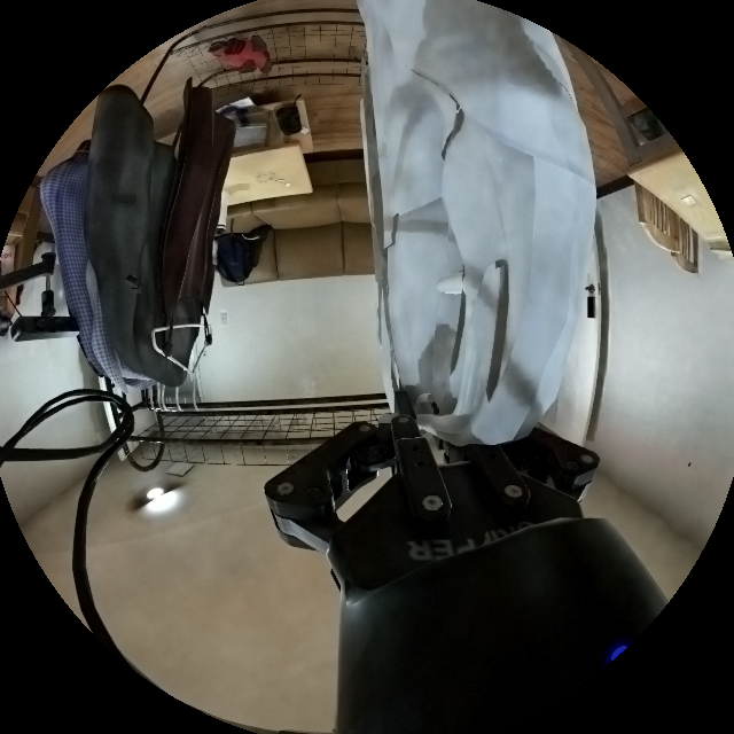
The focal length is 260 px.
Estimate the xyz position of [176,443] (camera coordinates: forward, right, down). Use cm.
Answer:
(51.5, -47.2, 18.9)

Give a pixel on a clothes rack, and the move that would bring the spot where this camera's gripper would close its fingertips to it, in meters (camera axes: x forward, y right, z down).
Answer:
(143, 469), offset (0.392, -0.711, 0.289)

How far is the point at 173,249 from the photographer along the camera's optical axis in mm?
449

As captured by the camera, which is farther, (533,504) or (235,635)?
(235,635)

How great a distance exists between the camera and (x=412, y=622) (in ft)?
0.084

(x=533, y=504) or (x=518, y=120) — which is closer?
(x=518, y=120)

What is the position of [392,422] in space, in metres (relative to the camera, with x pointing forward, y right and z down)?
(0.118, 0.012, 0.025)

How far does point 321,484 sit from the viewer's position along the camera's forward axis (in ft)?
0.260

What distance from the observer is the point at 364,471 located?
11.5 cm

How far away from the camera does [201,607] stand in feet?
2.465

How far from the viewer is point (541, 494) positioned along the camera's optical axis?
0.218 feet

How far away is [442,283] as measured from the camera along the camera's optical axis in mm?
92

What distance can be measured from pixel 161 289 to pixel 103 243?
7.38 inches

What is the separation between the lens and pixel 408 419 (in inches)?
4.74

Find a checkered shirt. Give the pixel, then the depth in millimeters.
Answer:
[99, 344], 303 millimeters

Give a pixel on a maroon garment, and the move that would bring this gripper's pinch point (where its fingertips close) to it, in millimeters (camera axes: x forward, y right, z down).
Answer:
[192, 227], offset (308, -451, -358)

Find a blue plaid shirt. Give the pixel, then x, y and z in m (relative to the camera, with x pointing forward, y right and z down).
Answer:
(82, 311), at (0.268, -0.518, -0.101)

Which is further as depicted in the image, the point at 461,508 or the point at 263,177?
the point at 263,177

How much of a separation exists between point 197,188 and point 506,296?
73.3 cm

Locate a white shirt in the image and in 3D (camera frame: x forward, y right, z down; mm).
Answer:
(514, 182), at (31, 24, -30)

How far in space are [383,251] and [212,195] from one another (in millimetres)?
600

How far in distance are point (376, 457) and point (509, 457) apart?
2.62 inches
